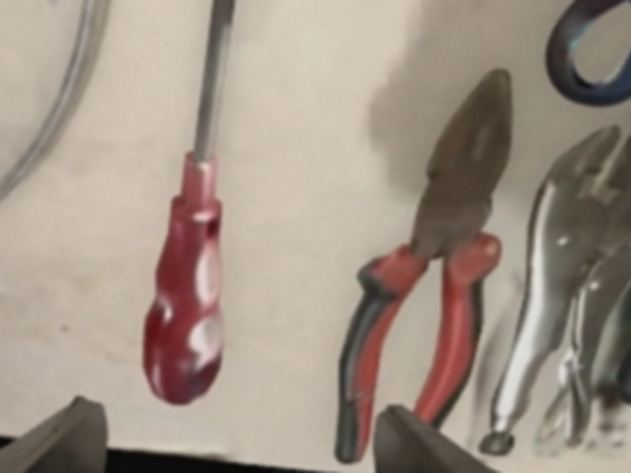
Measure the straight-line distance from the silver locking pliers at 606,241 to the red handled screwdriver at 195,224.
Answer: 160 mm
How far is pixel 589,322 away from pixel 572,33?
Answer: 125 mm
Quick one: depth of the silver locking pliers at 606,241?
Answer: 308 mm
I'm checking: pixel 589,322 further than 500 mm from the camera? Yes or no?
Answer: no
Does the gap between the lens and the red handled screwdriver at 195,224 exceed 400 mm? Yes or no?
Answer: no
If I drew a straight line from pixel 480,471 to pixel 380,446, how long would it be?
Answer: 39 mm
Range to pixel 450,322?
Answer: 326 mm
